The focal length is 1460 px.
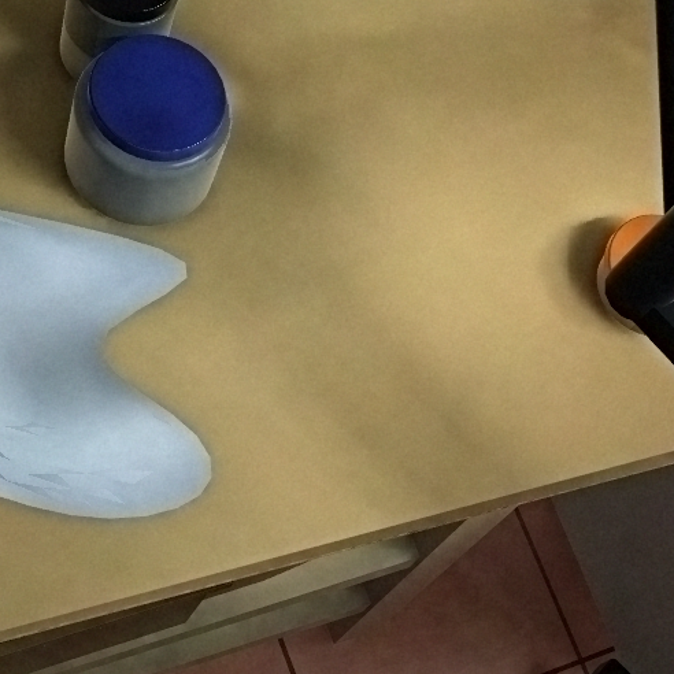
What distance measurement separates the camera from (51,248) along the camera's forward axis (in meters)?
0.82

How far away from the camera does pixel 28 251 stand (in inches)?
31.86

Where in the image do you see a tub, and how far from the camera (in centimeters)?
(143, 134), 79.4 centimeters

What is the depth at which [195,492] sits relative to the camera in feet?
2.62

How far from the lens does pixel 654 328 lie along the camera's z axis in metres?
0.70

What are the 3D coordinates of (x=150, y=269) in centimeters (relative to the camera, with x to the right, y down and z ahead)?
(-10.8, -3.9, 84.0)

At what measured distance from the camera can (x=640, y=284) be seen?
2.233ft

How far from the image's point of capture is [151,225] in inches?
33.70

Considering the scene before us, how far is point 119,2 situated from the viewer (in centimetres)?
81.3

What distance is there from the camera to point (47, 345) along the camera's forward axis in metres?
0.80

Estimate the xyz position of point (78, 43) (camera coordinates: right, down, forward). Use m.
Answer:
(-0.151, -0.171, 0.851)

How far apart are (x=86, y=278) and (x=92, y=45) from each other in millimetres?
137

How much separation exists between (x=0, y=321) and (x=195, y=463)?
13.2cm
